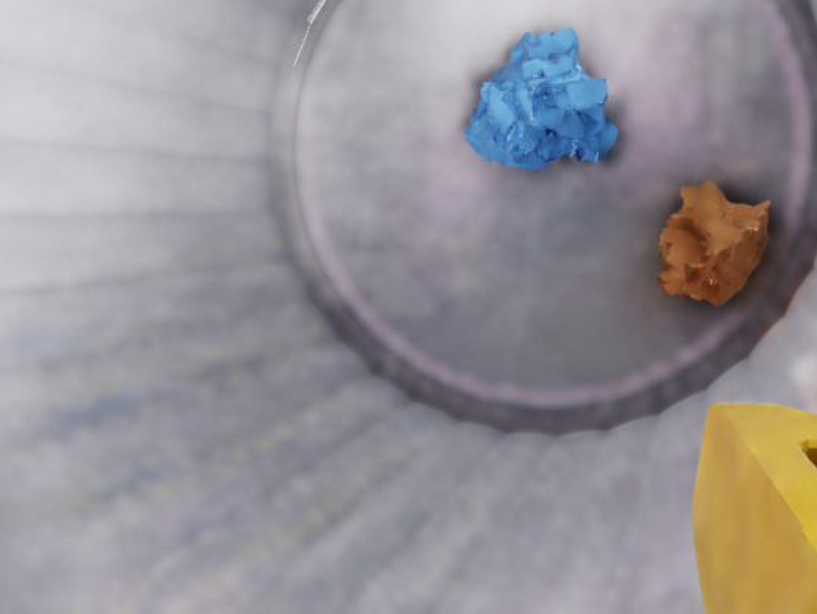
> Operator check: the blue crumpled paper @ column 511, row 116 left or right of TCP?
right
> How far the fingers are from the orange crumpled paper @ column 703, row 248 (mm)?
roughly 286 millimetres
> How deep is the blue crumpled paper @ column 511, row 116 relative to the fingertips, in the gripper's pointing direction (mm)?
roughly 260 millimetres
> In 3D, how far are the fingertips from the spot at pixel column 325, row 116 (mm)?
roughly 331 millimetres
